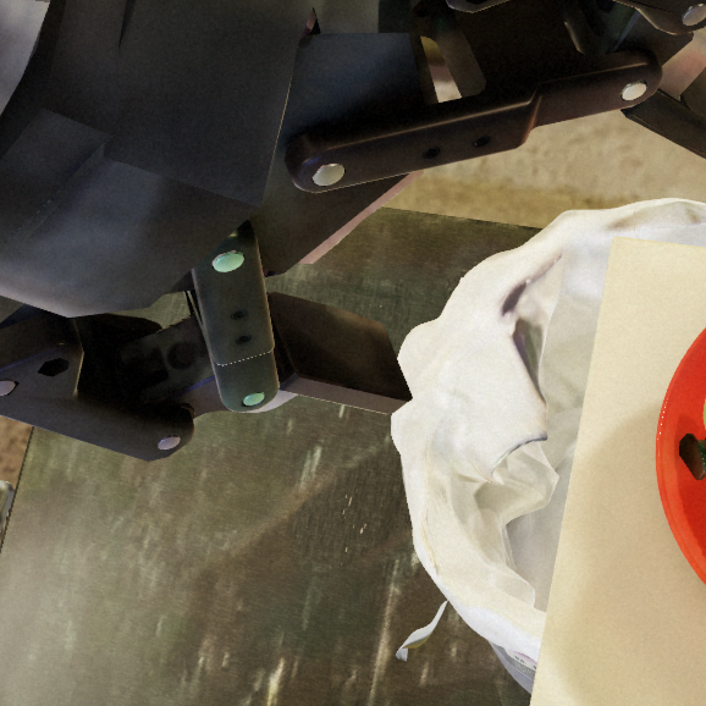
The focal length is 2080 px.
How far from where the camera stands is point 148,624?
135.5 centimetres

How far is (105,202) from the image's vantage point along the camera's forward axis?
29.9 cm

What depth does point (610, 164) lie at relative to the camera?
190.2 centimetres

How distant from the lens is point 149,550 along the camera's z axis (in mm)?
1376

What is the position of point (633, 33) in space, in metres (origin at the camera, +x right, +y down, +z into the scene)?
(0.048, -0.055, 0.354)

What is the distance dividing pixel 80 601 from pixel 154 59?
3.616 feet

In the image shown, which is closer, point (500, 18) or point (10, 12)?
point (10, 12)

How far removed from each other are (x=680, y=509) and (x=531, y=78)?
0.217 m

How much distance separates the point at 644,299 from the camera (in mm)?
606

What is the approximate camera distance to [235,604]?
1.355m

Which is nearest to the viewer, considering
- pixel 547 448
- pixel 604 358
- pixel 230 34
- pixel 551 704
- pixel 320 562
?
pixel 230 34

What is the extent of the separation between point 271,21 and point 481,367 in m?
0.746

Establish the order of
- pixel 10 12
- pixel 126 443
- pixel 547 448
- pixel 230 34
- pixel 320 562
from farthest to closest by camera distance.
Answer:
pixel 320 562 → pixel 547 448 → pixel 126 443 → pixel 230 34 → pixel 10 12

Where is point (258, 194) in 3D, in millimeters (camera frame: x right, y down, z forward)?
(-14, -24, 313)

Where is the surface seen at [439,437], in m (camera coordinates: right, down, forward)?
(0.044, 0.043, 1.056)

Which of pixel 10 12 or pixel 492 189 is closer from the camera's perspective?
pixel 10 12

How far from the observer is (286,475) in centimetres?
138.6

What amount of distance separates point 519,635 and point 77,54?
73.1cm

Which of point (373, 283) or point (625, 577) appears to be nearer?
point (625, 577)

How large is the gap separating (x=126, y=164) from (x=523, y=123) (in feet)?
0.274

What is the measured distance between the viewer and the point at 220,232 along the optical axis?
0.316 m

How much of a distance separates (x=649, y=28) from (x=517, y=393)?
0.706 metres

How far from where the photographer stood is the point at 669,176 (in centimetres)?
189.1
